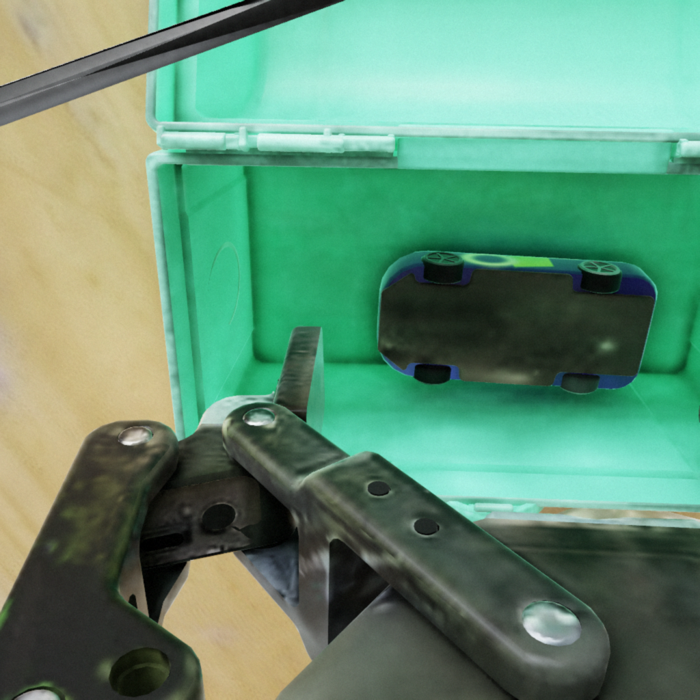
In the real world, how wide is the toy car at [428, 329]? ~3.3 centimeters
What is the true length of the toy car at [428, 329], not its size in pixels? ~6.7 centimeters
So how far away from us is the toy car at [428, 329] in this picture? ~18.2 centimeters
